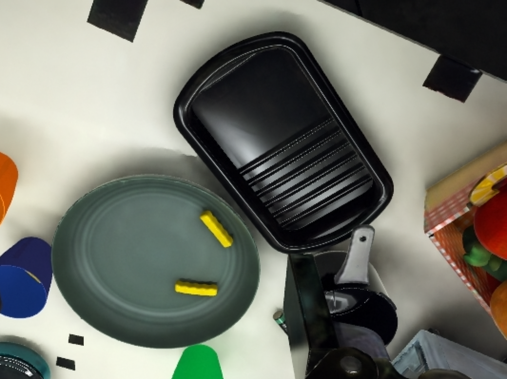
Operator: With a tolerance of 46 mm, is the gripper pointed at the spot at pixel (x=223, y=42)?
[A] Yes
[B] No
Robot: B
Operator: With a tolerance of 40 mm, is the gripper pointed at the spot at pixel (x=103, y=46)?
[A] Yes
[B] No
Robot: B
Operator: Give the depth of the black baking tray at pixel (x=256, y=142) relative to the camera.
[A] 1240 mm
[B] 426 mm
[C] 869 mm
[D] 608 mm
Robot: D
Operator: State the lateral offset of the black baking tray at pixel (x=256, y=142) with respect to the gripper tips.
[A] left: 78 mm
[B] right: 78 mm
Robot: B
Operator: Looking at the image, is the spot at pixel (x=358, y=149) situated on the gripper's left or right?
[A] left
[B] right
Robot: B
